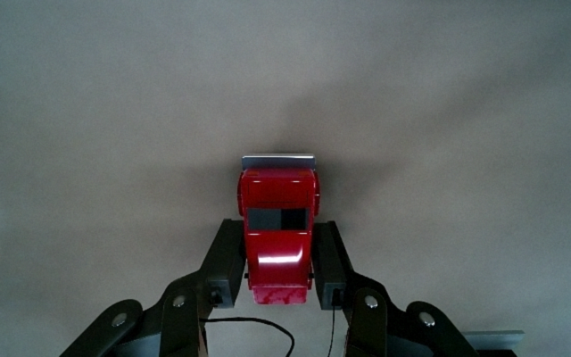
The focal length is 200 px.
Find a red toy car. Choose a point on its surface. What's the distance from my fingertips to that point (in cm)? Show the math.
Where the fingertips would meet: at (279, 229), depth: about 13.9 cm
Red toy car: at (289, 213), depth: about 10.5 cm
Forward = object depth - fingertip depth = 10.5 - 13.9 = -3.4 cm
Right of the fingertips: about 0.6 cm
Down from the fingertips: about -1.7 cm
Straight-line distance = sqrt(forward^2 + right^2 + down^2) = sqrt((-3.4)^2 + 0.6^2 + (-1.7)^2) = 3.8 cm
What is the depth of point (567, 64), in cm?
11.2
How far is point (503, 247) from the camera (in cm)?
17.2
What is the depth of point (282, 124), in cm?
12.7
